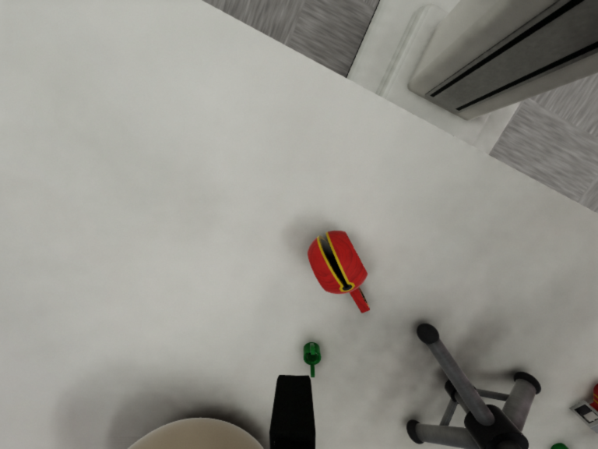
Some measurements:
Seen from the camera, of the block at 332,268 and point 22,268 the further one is point 22,268.
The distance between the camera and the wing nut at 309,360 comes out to 7.8 in.
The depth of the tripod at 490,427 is 6.2 in.
